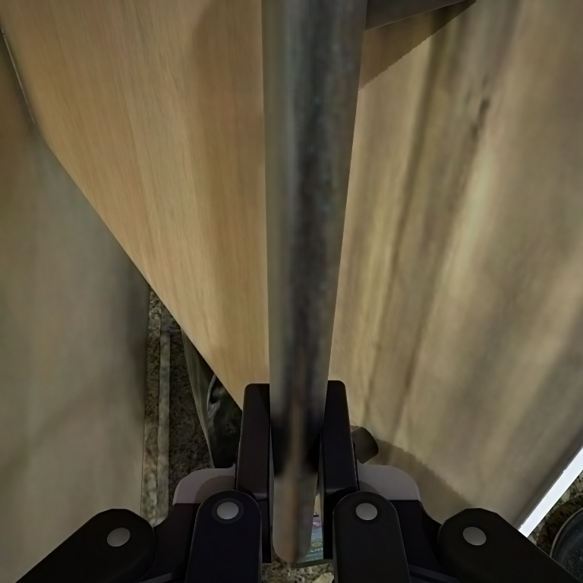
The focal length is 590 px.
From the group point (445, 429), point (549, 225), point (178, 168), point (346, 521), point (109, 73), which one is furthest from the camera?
point (109, 73)

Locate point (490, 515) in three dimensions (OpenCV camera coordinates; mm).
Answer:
(36, 40, 107)

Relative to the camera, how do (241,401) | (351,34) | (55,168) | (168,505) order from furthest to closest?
(168,505), (55,168), (241,401), (351,34)

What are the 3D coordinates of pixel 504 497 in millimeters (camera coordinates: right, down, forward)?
(45, 43, 125)

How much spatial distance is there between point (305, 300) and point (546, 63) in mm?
47

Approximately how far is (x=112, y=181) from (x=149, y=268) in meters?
0.049

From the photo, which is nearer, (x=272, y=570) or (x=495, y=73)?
(x=495, y=73)

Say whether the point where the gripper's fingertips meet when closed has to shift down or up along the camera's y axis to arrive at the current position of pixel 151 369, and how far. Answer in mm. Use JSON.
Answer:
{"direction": "down", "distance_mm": 83}

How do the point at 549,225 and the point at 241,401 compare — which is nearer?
the point at 549,225

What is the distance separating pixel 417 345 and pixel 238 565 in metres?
0.058

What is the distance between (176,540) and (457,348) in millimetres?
65

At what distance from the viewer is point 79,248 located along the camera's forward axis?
54.3 cm

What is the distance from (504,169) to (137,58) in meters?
0.149

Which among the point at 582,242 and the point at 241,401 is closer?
the point at 582,242

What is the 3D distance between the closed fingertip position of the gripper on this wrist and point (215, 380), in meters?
0.576

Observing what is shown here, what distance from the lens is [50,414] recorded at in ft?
1.385

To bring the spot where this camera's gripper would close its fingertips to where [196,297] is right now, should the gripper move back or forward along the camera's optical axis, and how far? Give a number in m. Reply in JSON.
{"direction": "forward", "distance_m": 0.108}

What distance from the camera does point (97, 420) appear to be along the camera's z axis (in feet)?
1.826

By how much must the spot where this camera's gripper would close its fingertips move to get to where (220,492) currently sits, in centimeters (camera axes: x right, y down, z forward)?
(-1.4, 0.7, -4.1)

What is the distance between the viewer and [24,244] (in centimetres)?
39.9

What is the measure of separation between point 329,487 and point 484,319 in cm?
4.4

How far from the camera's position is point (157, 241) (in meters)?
0.278

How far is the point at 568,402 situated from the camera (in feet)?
0.320

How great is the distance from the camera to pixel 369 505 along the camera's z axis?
10.9 centimetres

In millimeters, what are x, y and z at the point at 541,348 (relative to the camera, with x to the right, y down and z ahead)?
(41, 9, 97)

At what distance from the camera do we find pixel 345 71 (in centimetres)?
6.8

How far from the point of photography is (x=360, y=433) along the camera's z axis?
0.552 ft
